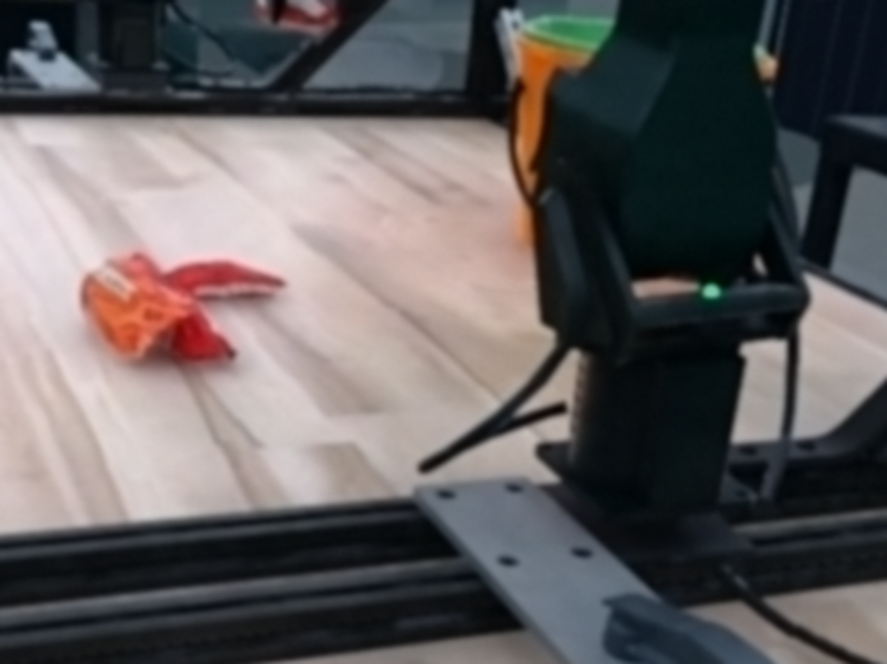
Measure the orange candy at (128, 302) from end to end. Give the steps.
Actual span ≈ 4.9 cm
Opposite edges: (98, 332), (162, 270)
Span in pixels = √((162 - 98)² + (332 - 270)²) = 89 px
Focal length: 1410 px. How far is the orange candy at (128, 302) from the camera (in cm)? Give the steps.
Depth = focal length × actual span / span in pixels = 1410 × 4.9 / 89 = 77.6 cm
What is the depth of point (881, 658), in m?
0.513
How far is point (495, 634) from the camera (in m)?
0.504
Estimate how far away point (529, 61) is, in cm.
93.0
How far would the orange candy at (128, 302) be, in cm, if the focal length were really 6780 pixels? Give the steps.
Depth = focal length × actual span / span in pixels = 6780 × 4.9 / 89 = 373.3 cm
